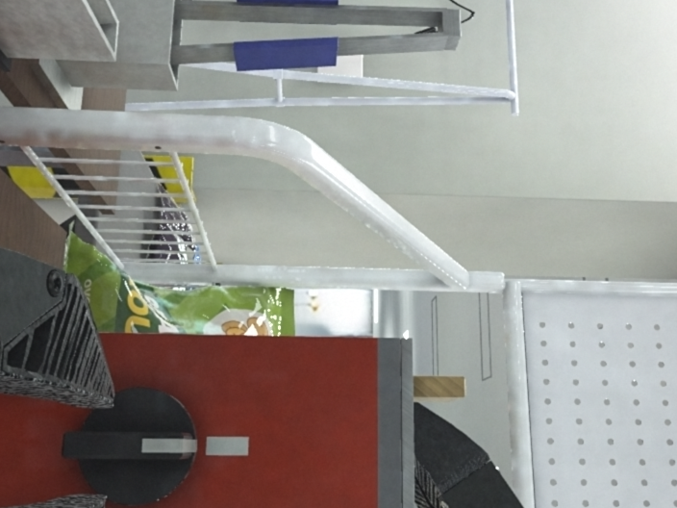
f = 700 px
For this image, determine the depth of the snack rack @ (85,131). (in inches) 13.4 in
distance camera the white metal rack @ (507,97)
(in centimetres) 156.8 cm
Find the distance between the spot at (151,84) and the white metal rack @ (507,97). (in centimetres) 125.8 cm
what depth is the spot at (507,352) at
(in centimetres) 58.8 cm
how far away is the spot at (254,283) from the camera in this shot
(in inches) 23.2 in
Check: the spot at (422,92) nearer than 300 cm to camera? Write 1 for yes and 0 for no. 1
